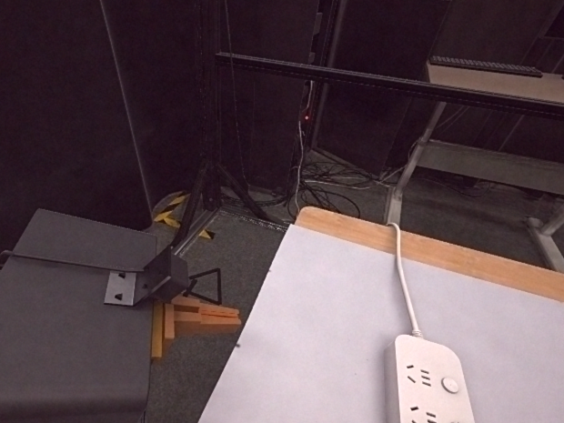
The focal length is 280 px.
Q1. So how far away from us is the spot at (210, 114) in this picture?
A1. around 1.28 m

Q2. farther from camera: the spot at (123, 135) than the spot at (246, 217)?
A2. no

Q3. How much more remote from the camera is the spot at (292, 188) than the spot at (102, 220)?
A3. around 0.63 m

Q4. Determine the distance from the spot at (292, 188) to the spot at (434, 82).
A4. around 0.83 m

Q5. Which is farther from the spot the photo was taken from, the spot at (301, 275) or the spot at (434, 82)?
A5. the spot at (434, 82)

